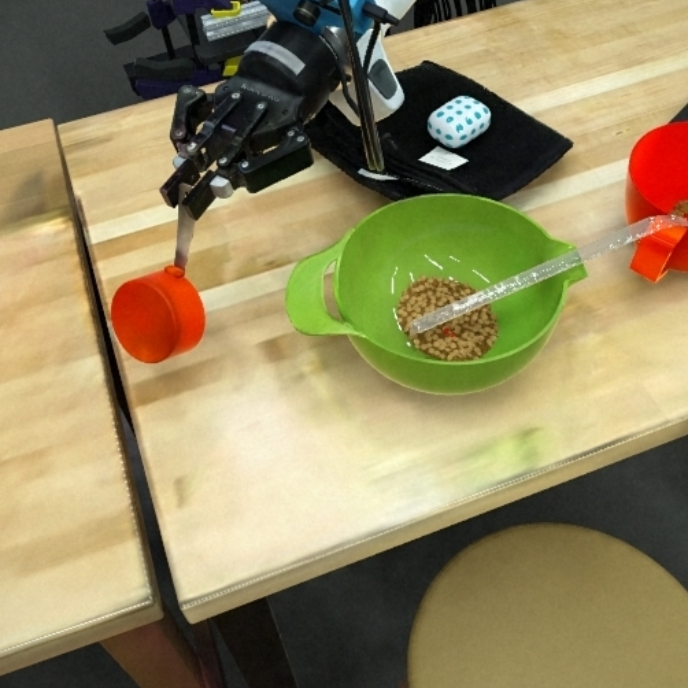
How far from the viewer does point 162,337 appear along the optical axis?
0.66 metres

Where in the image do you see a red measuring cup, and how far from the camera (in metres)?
(159,329), 0.654 metres

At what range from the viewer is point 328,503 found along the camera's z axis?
0.65m

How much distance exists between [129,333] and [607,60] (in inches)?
25.87

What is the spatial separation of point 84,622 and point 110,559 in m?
0.05

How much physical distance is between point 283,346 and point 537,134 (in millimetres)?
349

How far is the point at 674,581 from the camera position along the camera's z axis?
0.92m

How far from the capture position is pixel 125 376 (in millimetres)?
728

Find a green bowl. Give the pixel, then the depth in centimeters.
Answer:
[499,250], 73.6 centimeters

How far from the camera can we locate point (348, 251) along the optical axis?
702 mm

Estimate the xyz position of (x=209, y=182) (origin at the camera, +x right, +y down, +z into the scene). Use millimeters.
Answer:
(-105, -125, 628)

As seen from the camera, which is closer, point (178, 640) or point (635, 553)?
point (178, 640)

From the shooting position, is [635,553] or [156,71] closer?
[635,553]

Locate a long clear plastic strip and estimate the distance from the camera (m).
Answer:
(583, 255), 0.661 m

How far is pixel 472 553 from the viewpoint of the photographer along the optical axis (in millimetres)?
952

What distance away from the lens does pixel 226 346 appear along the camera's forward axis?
74.3cm

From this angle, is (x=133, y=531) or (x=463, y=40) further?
(x=463, y=40)

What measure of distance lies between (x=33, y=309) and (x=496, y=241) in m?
0.44

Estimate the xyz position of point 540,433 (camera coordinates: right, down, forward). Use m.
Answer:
(0.162, 0.074, 0.677)

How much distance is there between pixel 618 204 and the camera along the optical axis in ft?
2.71
